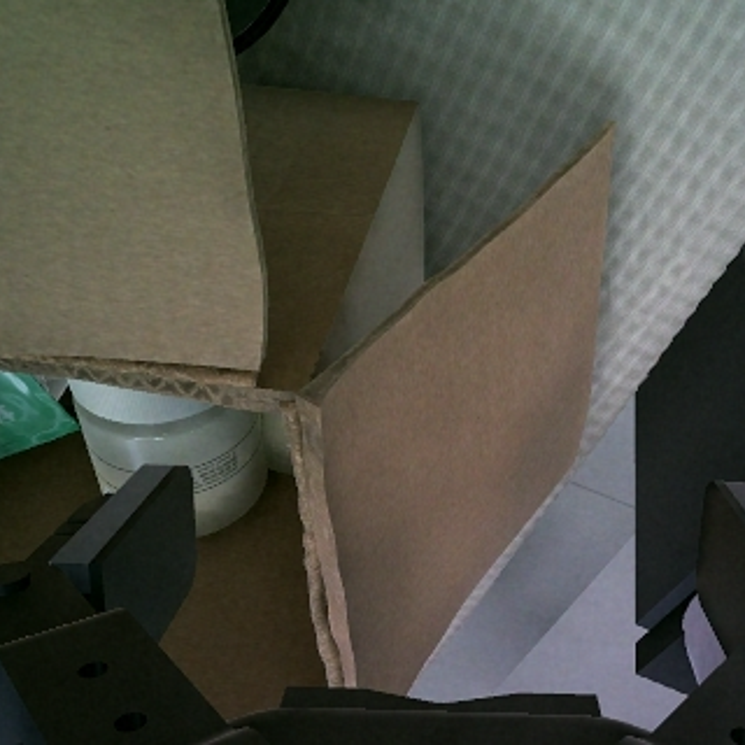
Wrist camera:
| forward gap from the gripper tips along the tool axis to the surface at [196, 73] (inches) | 1.1 |
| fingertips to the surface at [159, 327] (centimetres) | 8.6 |
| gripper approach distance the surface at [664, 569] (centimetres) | 32.7 |
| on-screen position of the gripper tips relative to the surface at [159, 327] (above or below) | below |
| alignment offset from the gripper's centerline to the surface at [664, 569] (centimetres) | right: 12.1; down: 18.4 |
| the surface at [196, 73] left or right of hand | left |
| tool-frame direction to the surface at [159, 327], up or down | up |
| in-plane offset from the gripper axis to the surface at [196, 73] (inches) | left: 1.8; up: 2.9 |
